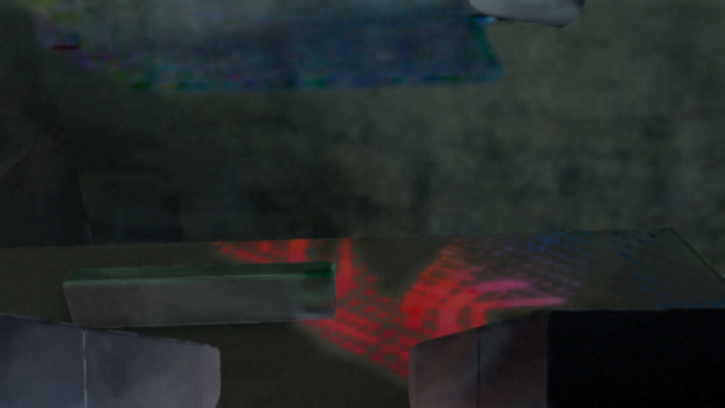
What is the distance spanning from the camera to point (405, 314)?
23.4 cm

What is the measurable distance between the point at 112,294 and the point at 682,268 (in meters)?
0.23

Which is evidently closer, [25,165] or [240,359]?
[240,359]

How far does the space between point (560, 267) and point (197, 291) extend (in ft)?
0.50

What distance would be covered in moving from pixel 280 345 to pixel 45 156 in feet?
2.36

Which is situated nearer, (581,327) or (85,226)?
(581,327)

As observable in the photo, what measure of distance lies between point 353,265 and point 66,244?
0.73 metres

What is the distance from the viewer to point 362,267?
0.864 ft

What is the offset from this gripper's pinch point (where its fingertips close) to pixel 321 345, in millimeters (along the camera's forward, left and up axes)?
(92, 5, -17)

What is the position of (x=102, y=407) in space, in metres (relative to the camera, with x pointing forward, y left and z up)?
(0.079, 0.034, -0.027)

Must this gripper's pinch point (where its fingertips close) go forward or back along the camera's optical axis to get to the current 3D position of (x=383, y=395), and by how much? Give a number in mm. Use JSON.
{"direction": "forward", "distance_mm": 69}

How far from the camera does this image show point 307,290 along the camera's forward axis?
22.3 centimetres

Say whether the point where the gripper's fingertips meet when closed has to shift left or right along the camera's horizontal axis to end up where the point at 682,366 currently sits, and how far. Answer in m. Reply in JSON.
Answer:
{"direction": "right", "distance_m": 0.040}

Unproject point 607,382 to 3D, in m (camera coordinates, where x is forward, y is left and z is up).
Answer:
(0.055, -0.023, -0.017)

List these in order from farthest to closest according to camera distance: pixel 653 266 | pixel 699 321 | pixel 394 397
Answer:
pixel 653 266
pixel 394 397
pixel 699 321

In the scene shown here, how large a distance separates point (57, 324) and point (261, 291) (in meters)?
0.15

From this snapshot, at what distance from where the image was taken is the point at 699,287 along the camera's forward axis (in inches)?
9.69

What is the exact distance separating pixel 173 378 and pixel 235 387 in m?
0.11

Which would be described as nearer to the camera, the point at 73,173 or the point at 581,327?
the point at 581,327

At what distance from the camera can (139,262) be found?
0.27 metres

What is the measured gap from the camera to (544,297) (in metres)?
0.24

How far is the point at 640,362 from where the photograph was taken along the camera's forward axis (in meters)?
0.06

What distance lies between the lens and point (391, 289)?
0.25 m

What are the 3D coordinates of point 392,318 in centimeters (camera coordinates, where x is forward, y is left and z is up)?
(23.1, -1.2, -4.4)

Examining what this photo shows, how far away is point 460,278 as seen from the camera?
25.5cm

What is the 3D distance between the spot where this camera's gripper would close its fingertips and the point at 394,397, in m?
0.08

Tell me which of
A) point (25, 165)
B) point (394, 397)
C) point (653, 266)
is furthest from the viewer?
point (25, 165)
